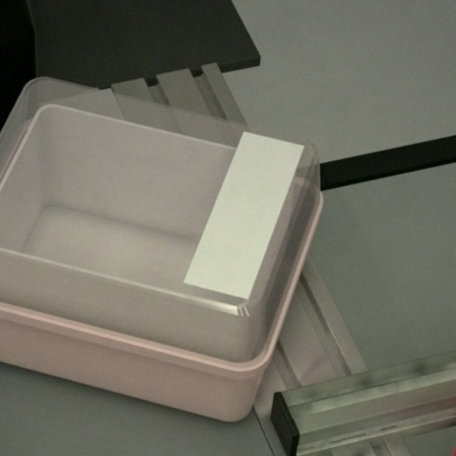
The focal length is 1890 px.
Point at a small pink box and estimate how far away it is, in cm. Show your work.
Position in the image: (75, 257)
Edges: (92, 385), (167, 105)
Span in the image = sqrt((167 - 92)^2 + (385 - 105)^2) = 290 px
Physical span ≈ 15.8 cm
Distance = focal length * physical span / span in the image = 1890 * 15.8 / 290 = 103.0 cm
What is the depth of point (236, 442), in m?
1.009
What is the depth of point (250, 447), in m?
1.007
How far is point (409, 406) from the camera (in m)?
1.001
